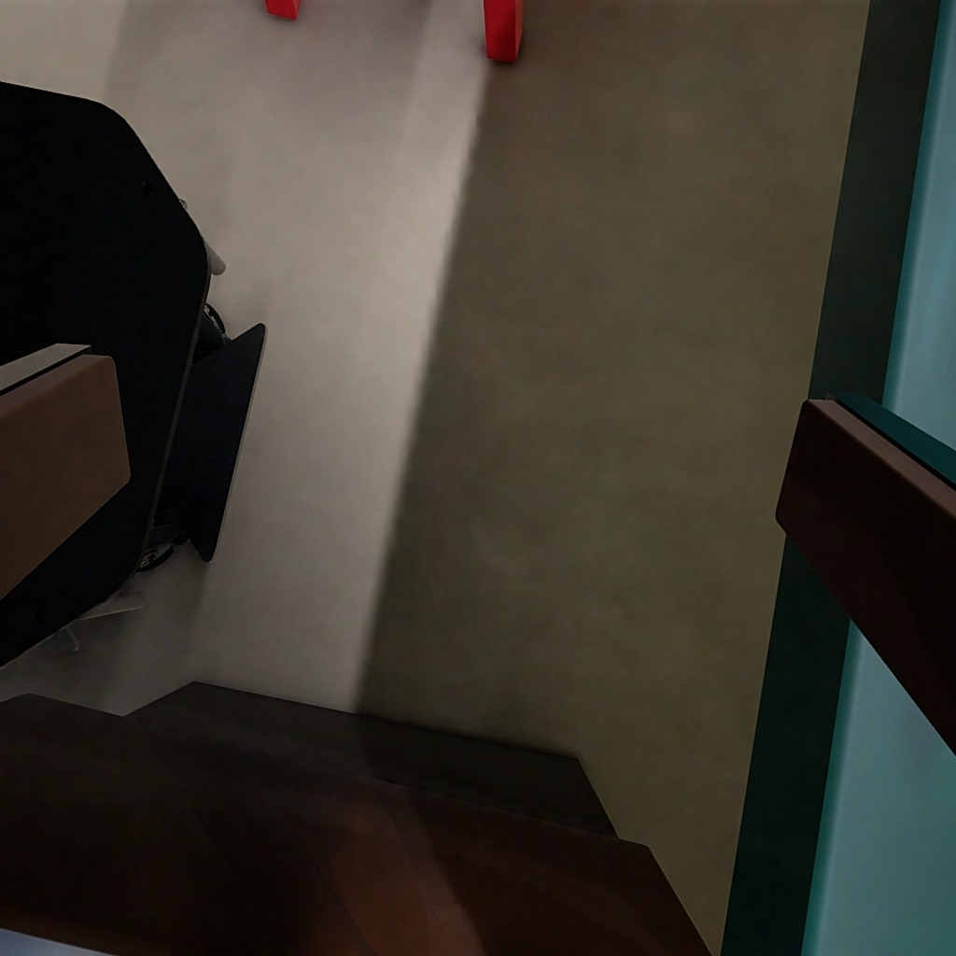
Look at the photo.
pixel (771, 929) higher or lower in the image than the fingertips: Lower
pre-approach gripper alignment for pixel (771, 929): Right 8.3 cm; down 16.9 cm
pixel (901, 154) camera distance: 22.0 cm
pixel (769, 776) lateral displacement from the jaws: Right 8.9 cm
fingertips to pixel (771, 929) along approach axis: 6.1 cm
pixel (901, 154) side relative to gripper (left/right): Right
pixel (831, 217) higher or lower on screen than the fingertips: Higher
